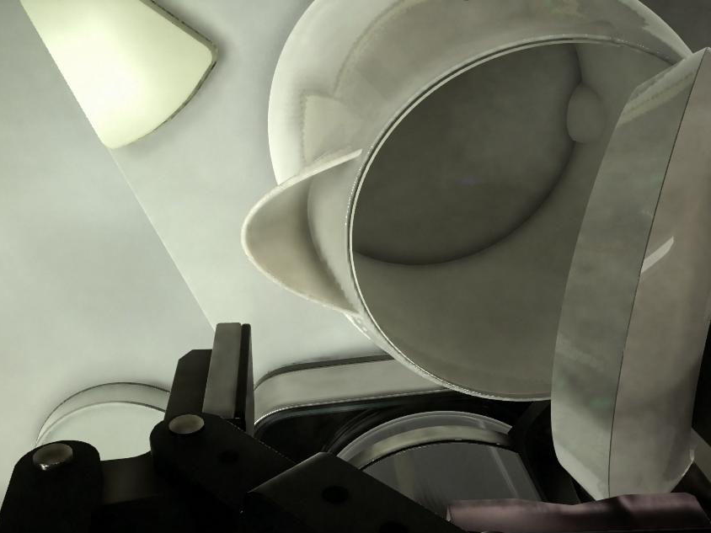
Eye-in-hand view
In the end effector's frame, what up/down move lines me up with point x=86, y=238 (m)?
down 0.107
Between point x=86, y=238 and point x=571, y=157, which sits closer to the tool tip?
point x=571, y=157
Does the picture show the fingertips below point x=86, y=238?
yes
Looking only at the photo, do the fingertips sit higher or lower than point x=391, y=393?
higher
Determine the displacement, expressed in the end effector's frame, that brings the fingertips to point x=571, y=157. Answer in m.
right 0.112, down 0.015, forward 0.235
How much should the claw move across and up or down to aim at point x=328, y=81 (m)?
left 0.021, up 0.040
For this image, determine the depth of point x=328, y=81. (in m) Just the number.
0.244
